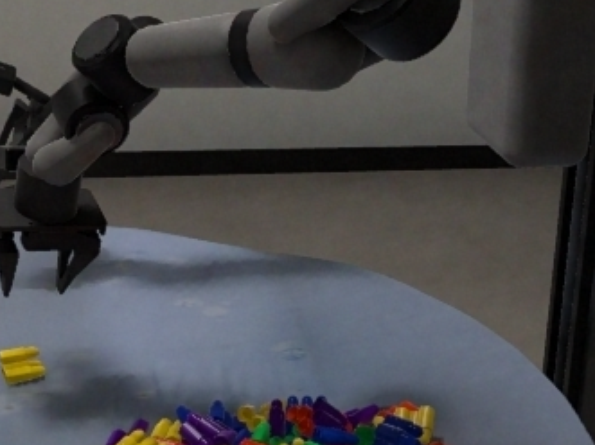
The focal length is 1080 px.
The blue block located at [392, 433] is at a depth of 38 inches.
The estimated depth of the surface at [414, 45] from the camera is 33 inches.
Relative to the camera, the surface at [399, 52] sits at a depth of 33 inches.
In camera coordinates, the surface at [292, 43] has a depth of 33 inches.
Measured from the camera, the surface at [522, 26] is 41 inches away.
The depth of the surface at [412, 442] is 37 inches.
